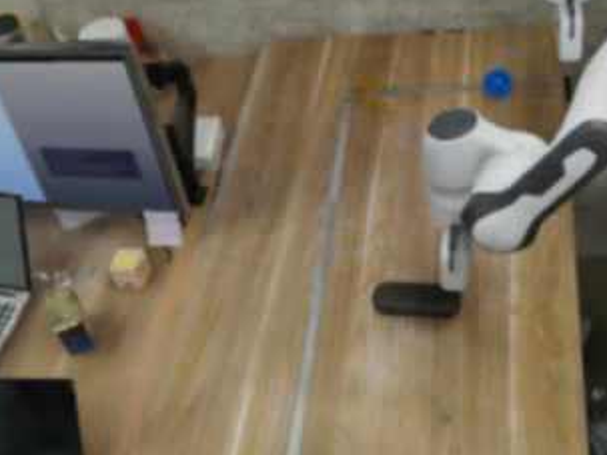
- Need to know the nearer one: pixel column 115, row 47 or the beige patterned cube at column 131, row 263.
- pixel column 115, row 47
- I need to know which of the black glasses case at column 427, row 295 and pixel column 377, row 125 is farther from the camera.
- pixel column 377, row 125
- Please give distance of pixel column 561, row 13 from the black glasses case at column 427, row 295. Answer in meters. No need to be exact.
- 0.5 meters
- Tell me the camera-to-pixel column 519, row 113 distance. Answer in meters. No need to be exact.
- 1.9 meters
